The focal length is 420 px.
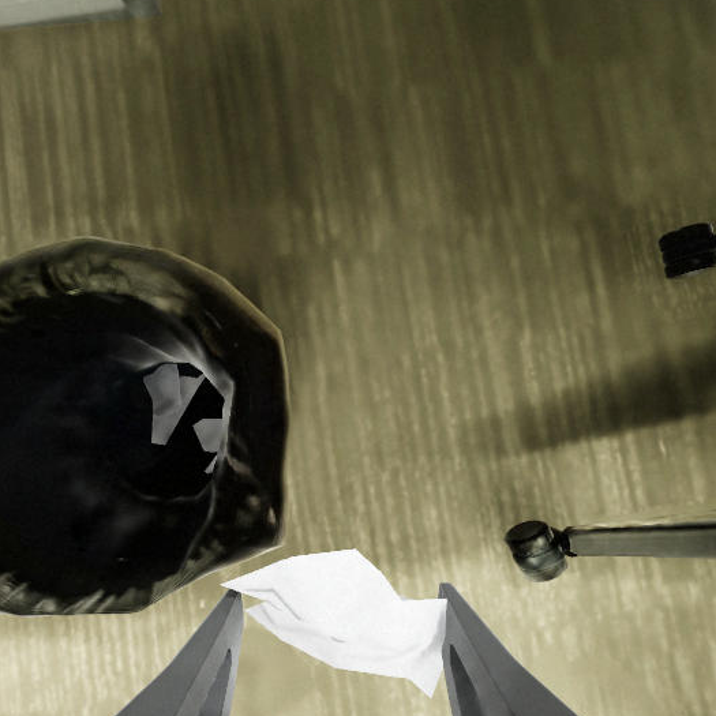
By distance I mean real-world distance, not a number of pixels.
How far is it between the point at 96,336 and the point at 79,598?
19.4 centimetres

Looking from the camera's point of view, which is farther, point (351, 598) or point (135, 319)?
point (135, 319)

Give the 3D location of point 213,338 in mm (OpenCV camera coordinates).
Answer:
(-96, -12, 277)

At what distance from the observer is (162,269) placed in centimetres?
28.2

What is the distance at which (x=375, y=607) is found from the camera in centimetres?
10.2

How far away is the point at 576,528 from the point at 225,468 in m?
0.391

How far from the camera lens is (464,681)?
4.08 inches

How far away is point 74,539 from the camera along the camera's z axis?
1.013 feet

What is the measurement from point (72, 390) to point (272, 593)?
36.1 centimetres

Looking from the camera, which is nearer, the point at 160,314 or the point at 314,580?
the point at 314,580

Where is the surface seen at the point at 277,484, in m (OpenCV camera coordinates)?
(-0.057, 0.089, 0.289)

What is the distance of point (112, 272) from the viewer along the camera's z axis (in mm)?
277

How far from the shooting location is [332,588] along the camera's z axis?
98 millimetres

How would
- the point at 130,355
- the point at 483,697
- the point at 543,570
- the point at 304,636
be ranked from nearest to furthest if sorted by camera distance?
the point at 483,697 → the point at 304,636 → the point at 130,355 → the point at 543,570

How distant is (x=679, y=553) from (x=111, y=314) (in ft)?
1.883

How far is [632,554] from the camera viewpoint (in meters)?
0.443

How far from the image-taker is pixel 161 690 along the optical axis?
77 millimetres

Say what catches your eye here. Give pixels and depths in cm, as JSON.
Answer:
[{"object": "white crumpled paper", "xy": [381, 637], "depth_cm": 10.0}, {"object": "bin", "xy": [10, 484], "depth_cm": 30.6}, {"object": "white paper scrap", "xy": [162, 394], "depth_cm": 44.8}]
